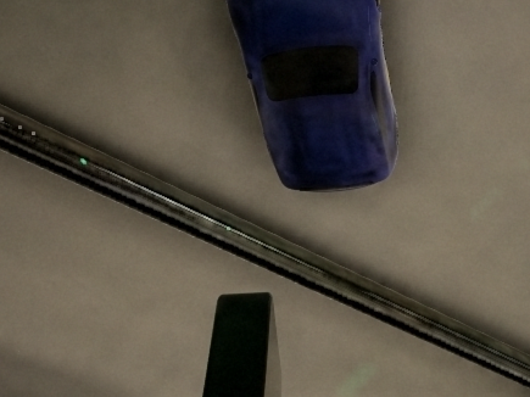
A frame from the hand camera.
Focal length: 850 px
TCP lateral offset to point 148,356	9.0 cm to the left
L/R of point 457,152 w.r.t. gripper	right
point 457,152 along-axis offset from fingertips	9.9 cm
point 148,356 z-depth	30.0 cm
